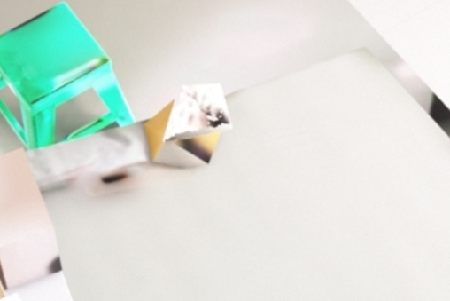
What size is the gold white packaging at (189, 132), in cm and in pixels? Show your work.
Actual span ≈ 17.1 cm
Edge pixels: (179, 87), (197, 166)
Span in the image = √((197 - 179)² + (166 - 87)²) = 81 px
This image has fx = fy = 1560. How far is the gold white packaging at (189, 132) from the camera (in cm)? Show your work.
Distance from the camera = focal length · actual span / span in the image = 1560 · 17.1 / 81 = 329.3 cm
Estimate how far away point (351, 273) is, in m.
3.127
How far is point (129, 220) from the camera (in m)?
3.214
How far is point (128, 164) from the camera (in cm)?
329.2
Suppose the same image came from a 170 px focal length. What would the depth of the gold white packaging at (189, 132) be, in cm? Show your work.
Distance from the camera = focal length · actual span / span in the image = 170 · 17.1 / 81 = 35.9 cm
